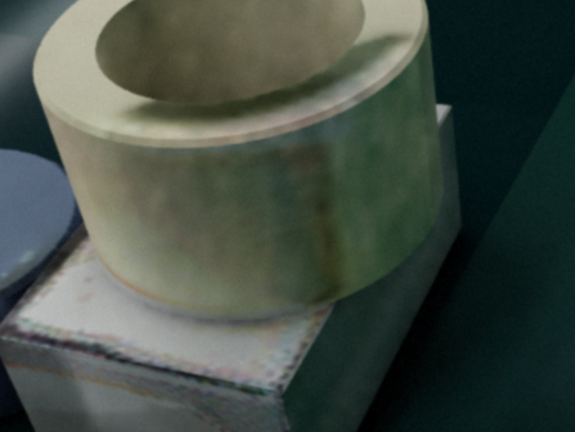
In camera coordinates, the cream roll at 297,124 has a depth of 286 millimetres.
The picture puts the spot at 324,97 at a depth of 293 millimetres.
In camera coordinates, the spot at 506,328 has a depth of 380 millimetres.
The segment joining the cream roll at 297,124 and the spot at 438,86 has a length of 226 millimetres.
Along the camera's viewing axis, the spot at 109,333 is 328 millimetres out.
The spot at 46,179 is at a depth of 405 millimetres.
